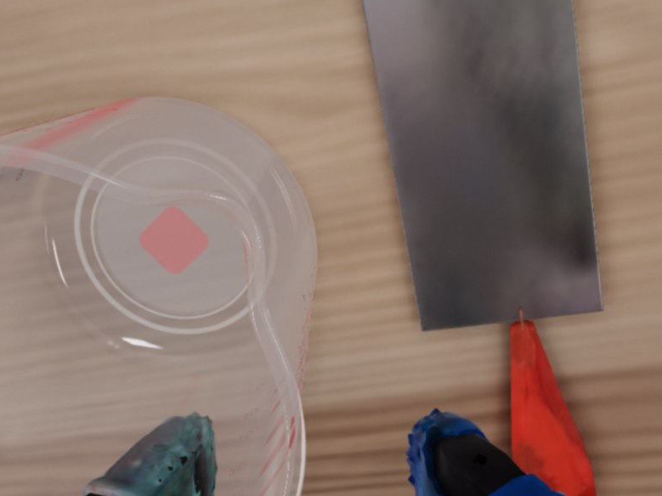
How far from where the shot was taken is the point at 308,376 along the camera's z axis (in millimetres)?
235

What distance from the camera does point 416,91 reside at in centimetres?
20.0

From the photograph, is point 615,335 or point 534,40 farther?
point 615,335

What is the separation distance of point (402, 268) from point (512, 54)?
0.188ft

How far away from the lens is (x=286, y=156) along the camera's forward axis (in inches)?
8.40

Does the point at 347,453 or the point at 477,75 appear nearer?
the point at 477,75

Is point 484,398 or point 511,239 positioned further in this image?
point 484,398

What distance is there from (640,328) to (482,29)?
8.2 cm

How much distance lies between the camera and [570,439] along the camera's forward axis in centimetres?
22.5

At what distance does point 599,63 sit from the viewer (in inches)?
7.71

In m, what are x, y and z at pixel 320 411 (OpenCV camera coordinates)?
(-0.003, 0.044, 0.238)

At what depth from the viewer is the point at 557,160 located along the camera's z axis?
0.202m

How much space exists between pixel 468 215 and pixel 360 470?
0.264 feet

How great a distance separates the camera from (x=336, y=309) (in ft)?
0.743

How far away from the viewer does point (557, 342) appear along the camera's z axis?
8.71 inches

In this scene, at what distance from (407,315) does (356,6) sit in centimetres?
7.6

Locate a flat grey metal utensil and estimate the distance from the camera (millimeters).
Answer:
(449, 125), 202 millimeters

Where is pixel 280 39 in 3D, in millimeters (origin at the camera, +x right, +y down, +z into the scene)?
(-12, -47, 203)
